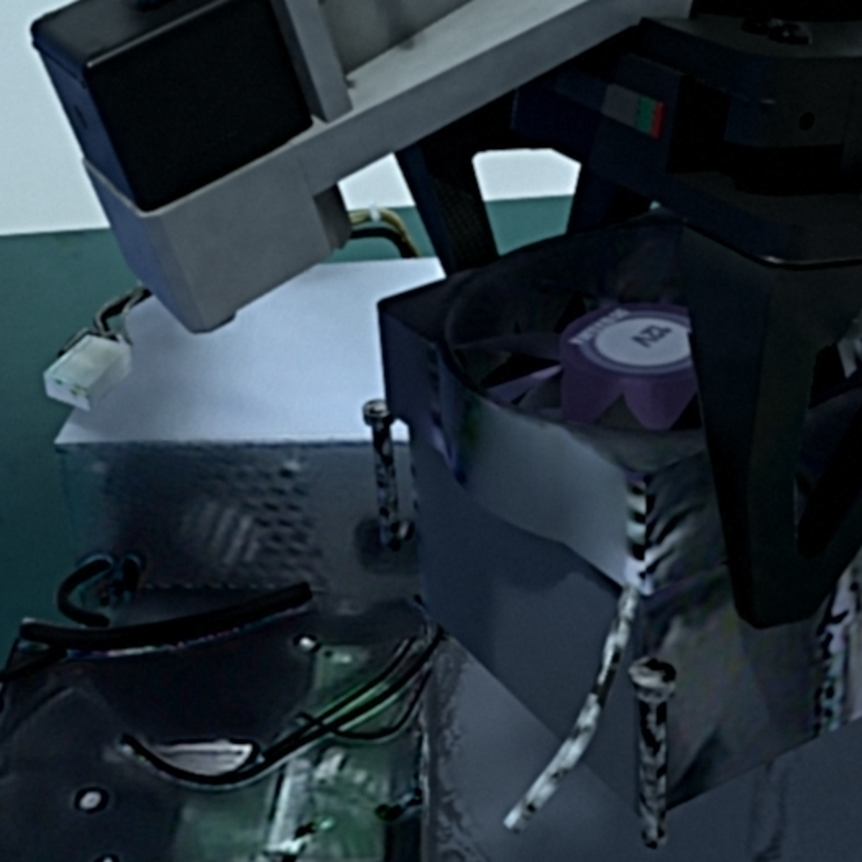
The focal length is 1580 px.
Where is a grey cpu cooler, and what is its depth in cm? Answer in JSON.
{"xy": [516, 503], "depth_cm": 27.1}
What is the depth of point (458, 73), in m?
0.229
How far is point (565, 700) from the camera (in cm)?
28.9
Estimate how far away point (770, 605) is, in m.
0.260
